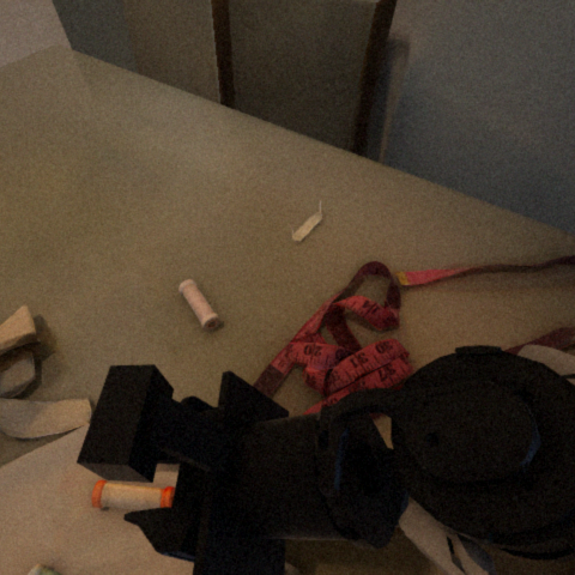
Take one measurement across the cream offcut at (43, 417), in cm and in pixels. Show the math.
Physical size ≈ 2.8 cm
Opposite edges: (43, 401), (43, 435)
Size in pixels = 435 - 401 = 34 px
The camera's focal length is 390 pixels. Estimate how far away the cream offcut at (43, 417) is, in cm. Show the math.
Distance = focal length × physical size / size in pixels = 390 × 2.8 / 34 = 32.1 cm
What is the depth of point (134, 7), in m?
0.931
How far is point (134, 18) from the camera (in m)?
0.953
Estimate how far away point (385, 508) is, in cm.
18.3
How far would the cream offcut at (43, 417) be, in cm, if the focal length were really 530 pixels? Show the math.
Distance = focal length × physical size / size in pixels = 530 × 2.8 / 34 = 43.6 cm
